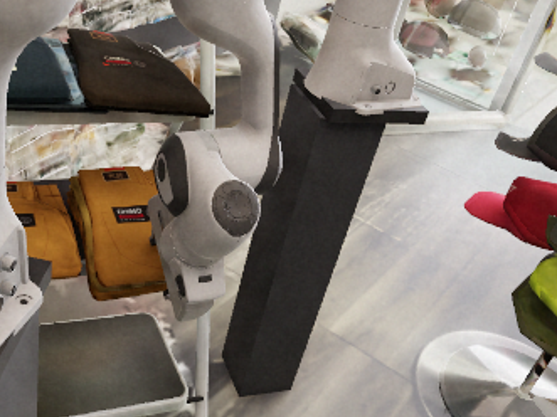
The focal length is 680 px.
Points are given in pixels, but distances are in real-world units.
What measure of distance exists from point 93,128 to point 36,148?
25.0 centimetres

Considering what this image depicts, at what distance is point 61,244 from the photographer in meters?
1.118

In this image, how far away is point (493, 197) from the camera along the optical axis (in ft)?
5.715

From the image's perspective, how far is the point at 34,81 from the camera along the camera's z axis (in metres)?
0.989

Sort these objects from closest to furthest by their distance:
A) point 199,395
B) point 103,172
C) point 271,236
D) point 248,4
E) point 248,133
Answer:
point 248,4
point 248,133
point 103,172
point 199,395
point 271,236

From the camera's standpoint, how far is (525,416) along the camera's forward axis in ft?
5.713

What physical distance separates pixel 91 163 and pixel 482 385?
1333mm

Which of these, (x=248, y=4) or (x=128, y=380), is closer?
(x=248, y=4)

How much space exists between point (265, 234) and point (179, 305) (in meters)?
0.470

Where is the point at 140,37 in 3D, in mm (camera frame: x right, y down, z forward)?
(-566, -692, 2805)

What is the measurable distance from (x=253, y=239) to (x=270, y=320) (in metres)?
0.183

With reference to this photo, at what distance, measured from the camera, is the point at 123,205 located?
116.1 cm

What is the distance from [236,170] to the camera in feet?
3.042

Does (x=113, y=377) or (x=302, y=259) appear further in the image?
(x=302, y=259)

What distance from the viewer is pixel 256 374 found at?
1591 millimetres

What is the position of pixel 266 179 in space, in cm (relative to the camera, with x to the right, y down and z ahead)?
(-1.8, -4.0, 96.1)

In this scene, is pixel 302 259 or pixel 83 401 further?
pixel 302 259

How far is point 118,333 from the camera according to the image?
1.399 m

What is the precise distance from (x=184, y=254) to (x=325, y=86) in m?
0.466

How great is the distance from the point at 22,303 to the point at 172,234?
321mm

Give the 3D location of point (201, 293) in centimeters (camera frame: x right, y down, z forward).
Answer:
(-11.2, 12.2, 96.2)

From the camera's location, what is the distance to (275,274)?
1.419 metres

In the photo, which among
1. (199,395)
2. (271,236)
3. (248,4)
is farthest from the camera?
(271,236)
